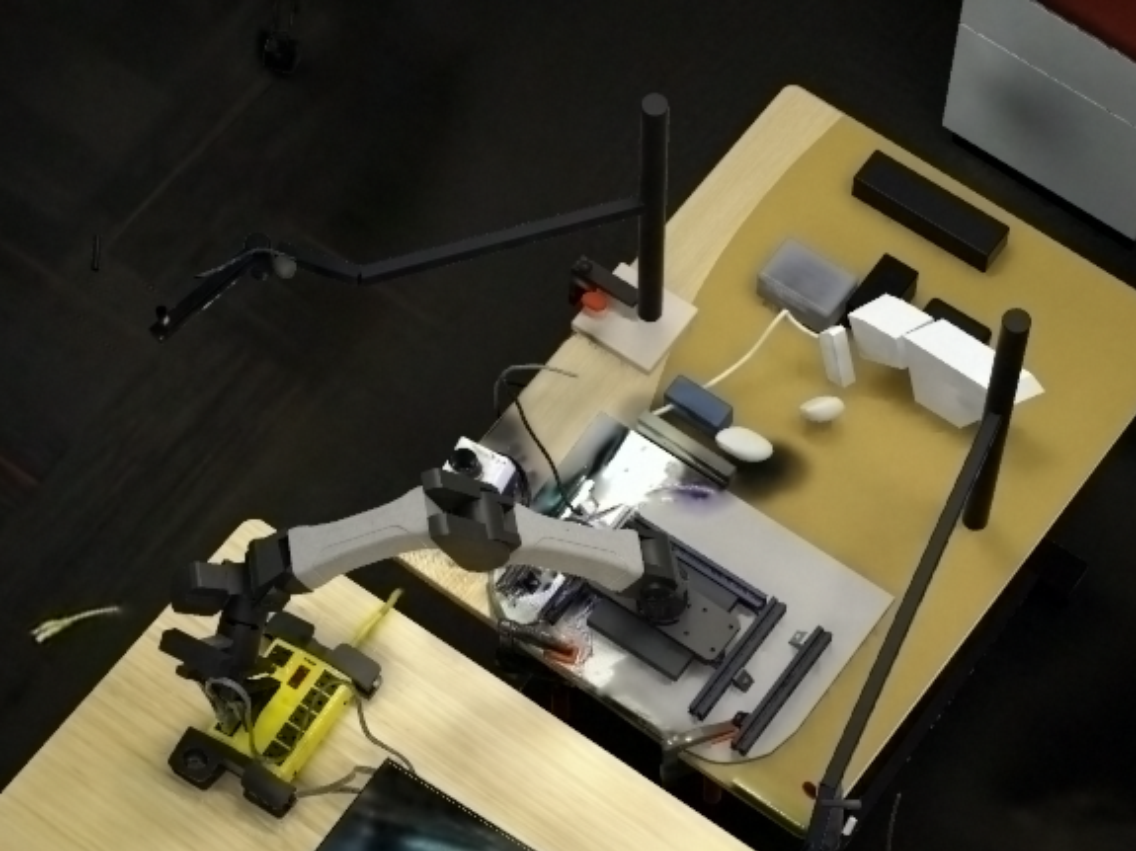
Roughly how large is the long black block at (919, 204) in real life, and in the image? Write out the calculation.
Physical size ~ 22.5 cm
Edges: (859, 169), (1000, 252)
Size in the image = sqrt((1000 - 859)**2 + (252 - 169)**2) = 164 px
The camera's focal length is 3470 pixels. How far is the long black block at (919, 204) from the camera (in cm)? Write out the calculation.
Depth = focal length * physical size / size in the image = 3470 * 22.5 / 164 = 476.1 cm
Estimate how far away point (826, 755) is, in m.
4.379
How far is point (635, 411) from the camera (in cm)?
461.4
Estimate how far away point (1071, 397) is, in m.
4.631
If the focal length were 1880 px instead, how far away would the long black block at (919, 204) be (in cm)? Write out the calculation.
Depth = focal length * physical size / size in the image = 1880 * 22.5 / 164 = 257.9 cm
